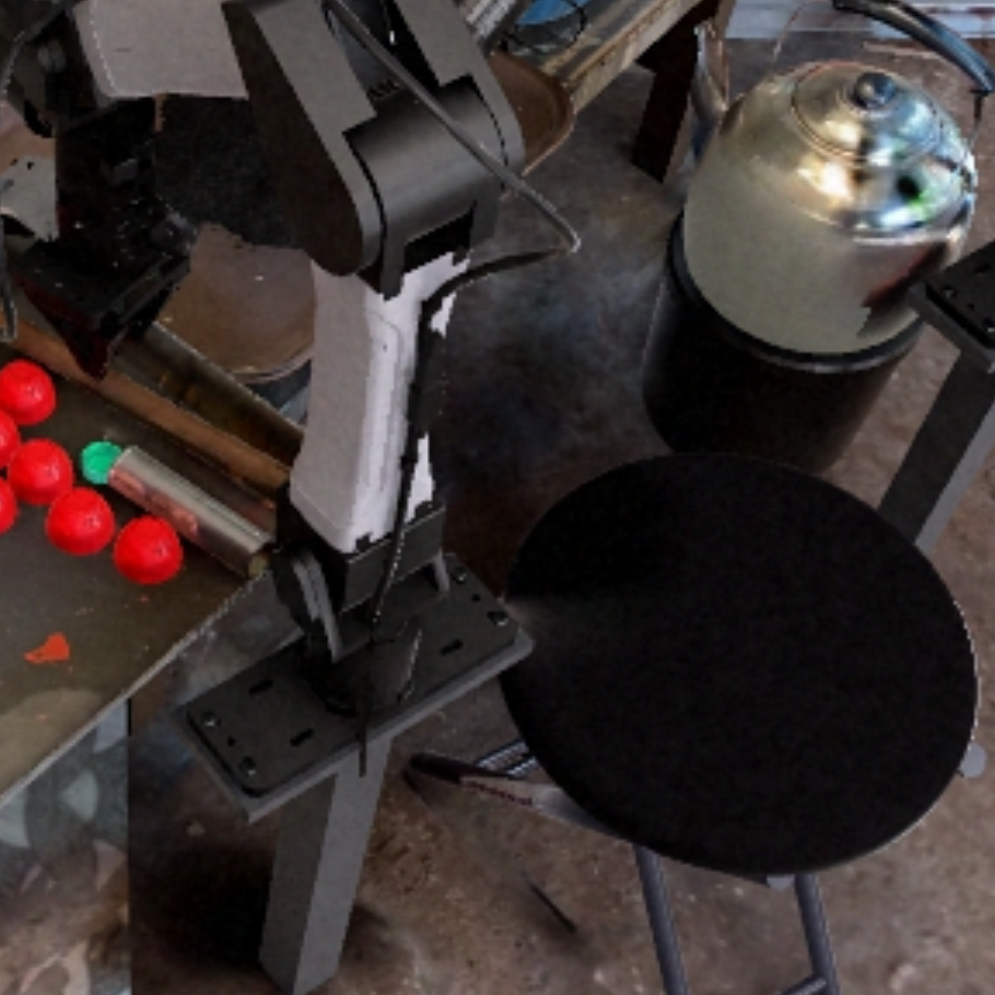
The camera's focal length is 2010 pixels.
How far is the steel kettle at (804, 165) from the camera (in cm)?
155.9
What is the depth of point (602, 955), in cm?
154.9
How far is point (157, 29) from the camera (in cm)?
96.2
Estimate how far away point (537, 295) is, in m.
1.902
